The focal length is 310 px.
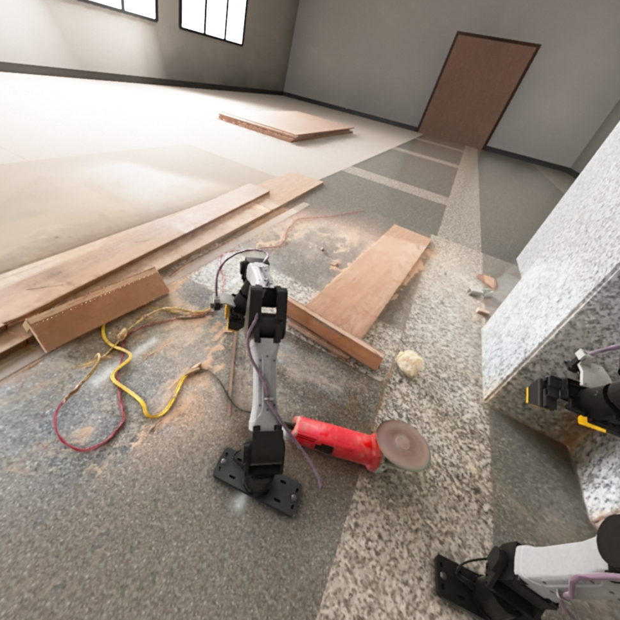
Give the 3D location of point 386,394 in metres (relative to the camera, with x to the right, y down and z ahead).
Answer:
(0.234, 0.262, 1.051)

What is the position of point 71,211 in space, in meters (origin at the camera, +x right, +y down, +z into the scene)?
(-1.191, -0.497, 1.379)

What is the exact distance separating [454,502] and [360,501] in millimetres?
247

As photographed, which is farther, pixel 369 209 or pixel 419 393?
pixel 369 209

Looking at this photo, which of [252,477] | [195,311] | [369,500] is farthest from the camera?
[195,311]

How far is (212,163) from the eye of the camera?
8.076 feet

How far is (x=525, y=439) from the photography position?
1.07 metres

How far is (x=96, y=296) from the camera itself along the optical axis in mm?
913

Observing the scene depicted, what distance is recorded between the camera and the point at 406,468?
2.481 ft

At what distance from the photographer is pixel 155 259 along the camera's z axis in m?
1.23

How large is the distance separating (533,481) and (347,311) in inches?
28.66

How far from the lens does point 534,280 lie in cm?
120.6

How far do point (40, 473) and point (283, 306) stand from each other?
0.62m

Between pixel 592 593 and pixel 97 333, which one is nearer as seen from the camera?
pixel 592 593

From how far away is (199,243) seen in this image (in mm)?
1403

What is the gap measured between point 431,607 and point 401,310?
0.98 meters

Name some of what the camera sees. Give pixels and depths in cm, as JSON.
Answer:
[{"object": "red angle grinder", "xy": [392, 443], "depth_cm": 79.8}, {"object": "short brown plank", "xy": [61, 321], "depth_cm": 82.7}, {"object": "wide brown board", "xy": [385, 271], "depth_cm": 165.9}]

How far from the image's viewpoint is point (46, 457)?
64.0 centimetres
